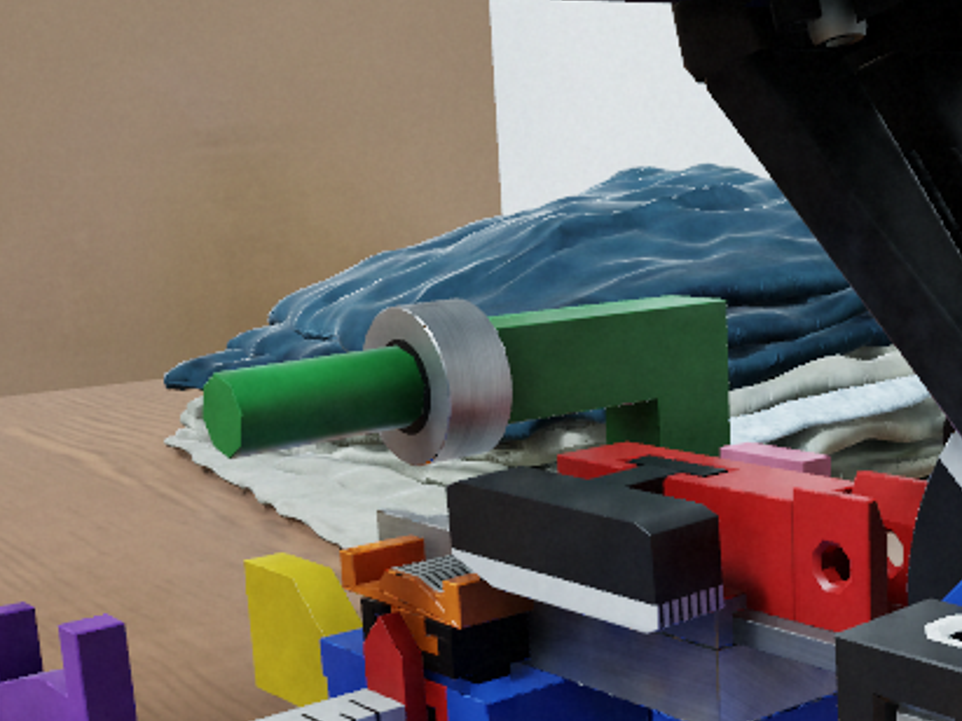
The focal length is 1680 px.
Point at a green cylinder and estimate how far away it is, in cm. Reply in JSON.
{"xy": [242, 408], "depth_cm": 28.3}
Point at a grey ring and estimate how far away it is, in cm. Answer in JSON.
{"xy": [466, 422], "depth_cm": 30.6}
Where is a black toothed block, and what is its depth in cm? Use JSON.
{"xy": [640, 584], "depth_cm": 26.8}
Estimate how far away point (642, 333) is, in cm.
33.8
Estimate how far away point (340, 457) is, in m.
0.668
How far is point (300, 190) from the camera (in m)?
1.038
